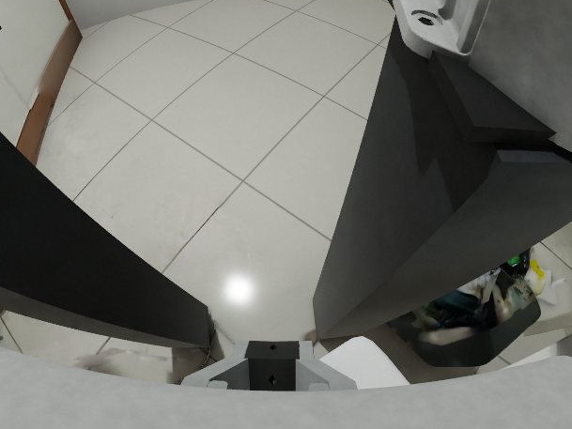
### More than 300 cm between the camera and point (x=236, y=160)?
Nope

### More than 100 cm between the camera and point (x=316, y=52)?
Yep

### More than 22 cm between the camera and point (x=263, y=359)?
Nope

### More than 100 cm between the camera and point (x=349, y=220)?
Nope

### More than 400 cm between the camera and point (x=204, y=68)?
Nope

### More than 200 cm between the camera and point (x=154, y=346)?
Nope

